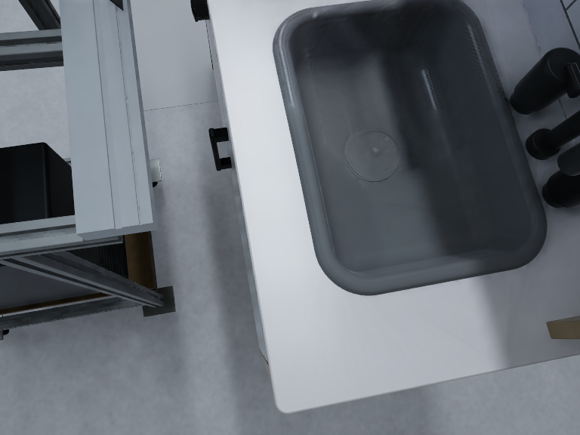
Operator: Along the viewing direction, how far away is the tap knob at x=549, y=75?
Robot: I'd estimate 32 centimeters.
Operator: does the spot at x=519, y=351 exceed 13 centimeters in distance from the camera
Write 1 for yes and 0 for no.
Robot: 1
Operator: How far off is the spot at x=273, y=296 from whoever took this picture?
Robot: About 31 centimeters from the camera.
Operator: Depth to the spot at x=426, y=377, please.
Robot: I'd estimate 31 centimeters.
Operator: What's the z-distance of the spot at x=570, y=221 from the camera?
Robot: Somewhere near 35 centimeters.
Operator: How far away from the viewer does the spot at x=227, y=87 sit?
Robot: The spot at x=227, y=87 sits about 35 centimeters away.
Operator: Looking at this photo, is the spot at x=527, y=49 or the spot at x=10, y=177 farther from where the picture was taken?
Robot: The spot at x=10, y=177 is further away.
